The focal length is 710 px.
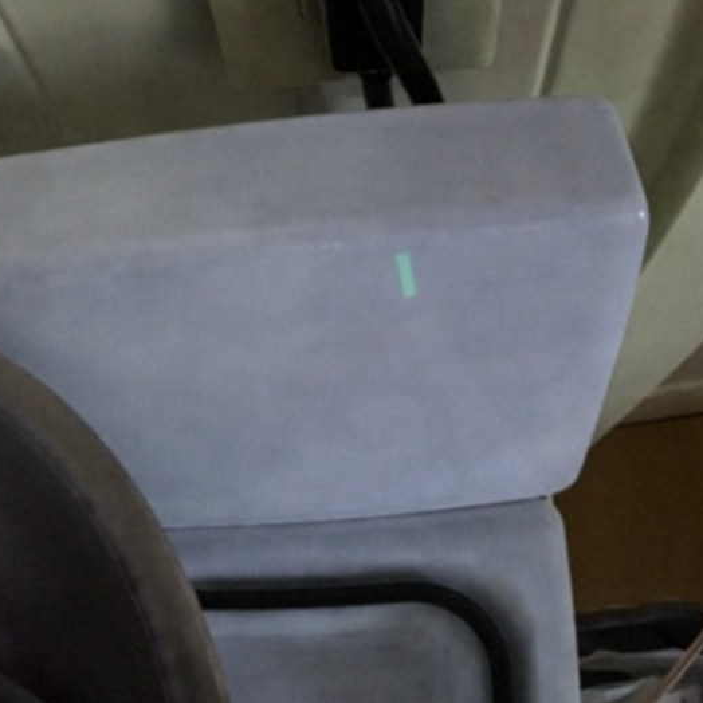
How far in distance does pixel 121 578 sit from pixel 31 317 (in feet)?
0.199

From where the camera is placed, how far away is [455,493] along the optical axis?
0.629ft

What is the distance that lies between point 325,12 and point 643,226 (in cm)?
8.6

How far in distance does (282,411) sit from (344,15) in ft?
0.306

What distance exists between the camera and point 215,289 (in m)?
0.140

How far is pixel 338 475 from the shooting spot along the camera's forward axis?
0.597ft

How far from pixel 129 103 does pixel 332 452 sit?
5.10 inches

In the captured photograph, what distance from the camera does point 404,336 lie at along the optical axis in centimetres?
15.2

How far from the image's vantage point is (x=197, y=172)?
13.8 cm

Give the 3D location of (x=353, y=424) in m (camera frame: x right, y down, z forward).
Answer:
(0.001, 0.017, 0.169)

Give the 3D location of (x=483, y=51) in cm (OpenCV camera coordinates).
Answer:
(4.1, -8.7, 19.7)

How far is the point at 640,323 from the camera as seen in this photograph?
379 mm

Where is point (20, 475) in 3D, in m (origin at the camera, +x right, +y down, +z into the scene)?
(-0.071, 0.029, 0.143)

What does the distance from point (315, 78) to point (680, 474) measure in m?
1.121

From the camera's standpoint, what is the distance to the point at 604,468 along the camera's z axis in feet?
3.700

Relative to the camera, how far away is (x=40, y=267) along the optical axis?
0.438 ft

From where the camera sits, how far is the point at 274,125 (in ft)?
0.464

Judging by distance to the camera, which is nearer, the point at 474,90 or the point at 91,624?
the point at 91,624

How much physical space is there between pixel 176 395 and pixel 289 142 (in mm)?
62
